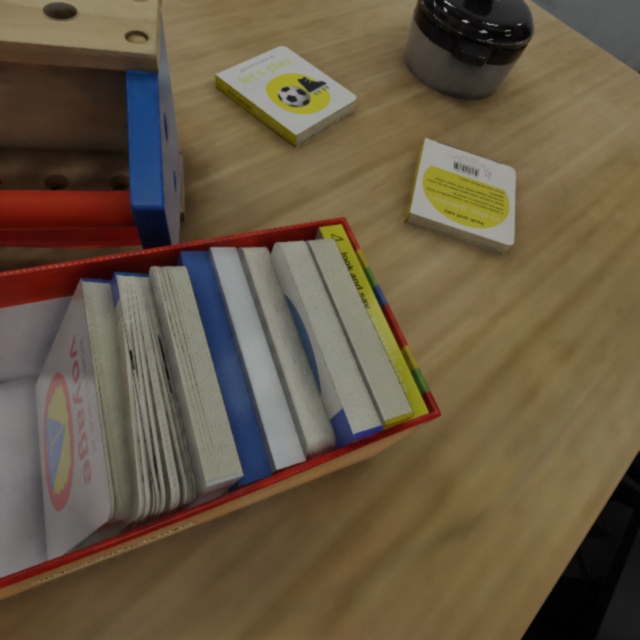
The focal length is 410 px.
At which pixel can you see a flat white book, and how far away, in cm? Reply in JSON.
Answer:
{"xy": [442, 190], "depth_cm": 34.9}

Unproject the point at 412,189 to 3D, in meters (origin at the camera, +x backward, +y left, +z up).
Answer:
(-0.353, -0.080, 0.113)

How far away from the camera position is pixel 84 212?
20.9 centimetres

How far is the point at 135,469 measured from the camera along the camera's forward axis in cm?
12.8

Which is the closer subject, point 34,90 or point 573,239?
point 34,90

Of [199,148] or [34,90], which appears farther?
[199,148]

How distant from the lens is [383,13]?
0.502 metres

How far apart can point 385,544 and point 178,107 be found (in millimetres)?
372

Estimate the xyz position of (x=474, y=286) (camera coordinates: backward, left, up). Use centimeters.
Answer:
(-32.1, -12.2, 2.6)

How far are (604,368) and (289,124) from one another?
320 millimetres

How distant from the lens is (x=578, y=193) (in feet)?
1.319

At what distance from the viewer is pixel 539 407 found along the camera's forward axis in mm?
280

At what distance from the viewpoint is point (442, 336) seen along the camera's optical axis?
293 millimetres

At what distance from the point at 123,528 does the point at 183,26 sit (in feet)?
1.529

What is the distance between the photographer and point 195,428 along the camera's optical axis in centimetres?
13.5

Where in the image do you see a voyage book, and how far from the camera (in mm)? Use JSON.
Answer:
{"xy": [72, 491], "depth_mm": 158}

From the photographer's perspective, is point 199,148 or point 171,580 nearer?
point 171,580

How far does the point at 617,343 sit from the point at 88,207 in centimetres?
37.7

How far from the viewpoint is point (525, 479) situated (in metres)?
0.254
